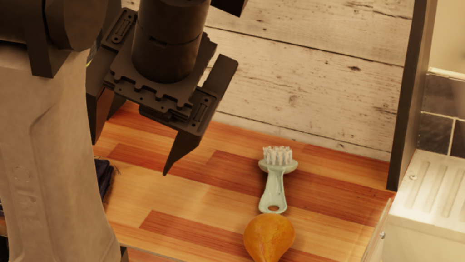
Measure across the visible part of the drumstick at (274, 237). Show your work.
True size ≈ 4.8 cm
Opposite edges: (243, 237), (294, 237)
Size in pixels = 294 - 243 = 51 px
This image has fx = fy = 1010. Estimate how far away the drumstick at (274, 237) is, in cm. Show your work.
Distance = focal length · true size / size in pixels = 1010 · 4.8 / 51 = 95.1 cm
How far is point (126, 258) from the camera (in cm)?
70.4
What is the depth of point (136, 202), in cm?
100.8
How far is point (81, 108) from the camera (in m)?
0.60
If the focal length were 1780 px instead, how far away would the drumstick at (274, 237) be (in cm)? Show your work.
Distance = focal length · true size / size in pixels = 1780 · 4.8 / 51 = 167.5 cm
